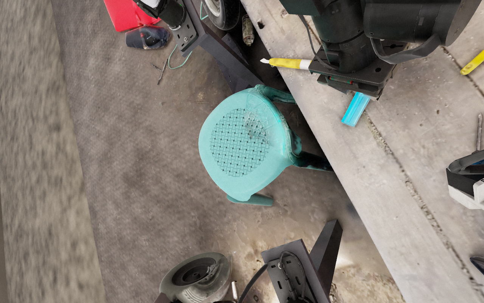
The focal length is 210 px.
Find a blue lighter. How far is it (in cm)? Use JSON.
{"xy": [360, 104], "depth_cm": 36.2}
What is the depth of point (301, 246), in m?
0.404
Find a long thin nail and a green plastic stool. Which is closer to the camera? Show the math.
Long thin nail: pixel (478, 142), depth ≈ 29.5 cm
Green plastic stool: pixel (247, 149), depth ≈ 64.7 cm
Comparison: 29.5 < 64.7
Closer to the camera: long thin nail
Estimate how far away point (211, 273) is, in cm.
101.5
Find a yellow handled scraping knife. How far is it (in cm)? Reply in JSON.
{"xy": [288, 62], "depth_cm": 43.1}
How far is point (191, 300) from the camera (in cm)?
91.7
